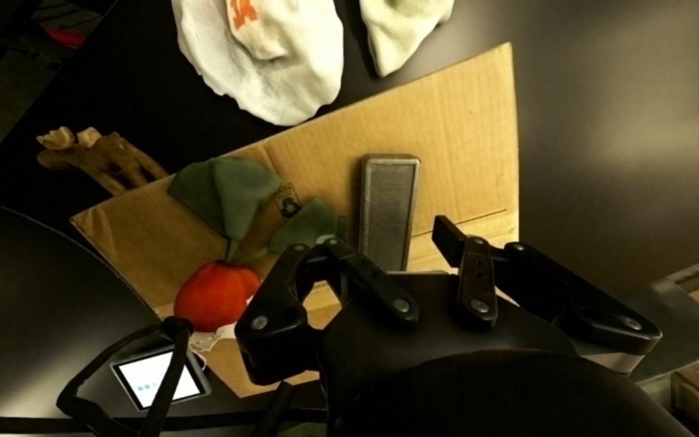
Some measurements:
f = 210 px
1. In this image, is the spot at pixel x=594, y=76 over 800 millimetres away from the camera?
no
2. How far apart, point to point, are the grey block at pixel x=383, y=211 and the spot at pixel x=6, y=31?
654 millimetres or so.
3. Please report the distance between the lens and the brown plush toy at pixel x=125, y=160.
Maybe 414 millimetres.
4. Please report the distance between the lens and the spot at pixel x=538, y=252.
Depth: 110 millimetres.
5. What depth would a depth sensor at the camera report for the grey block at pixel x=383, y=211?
Somewhere near 203 millimetres.
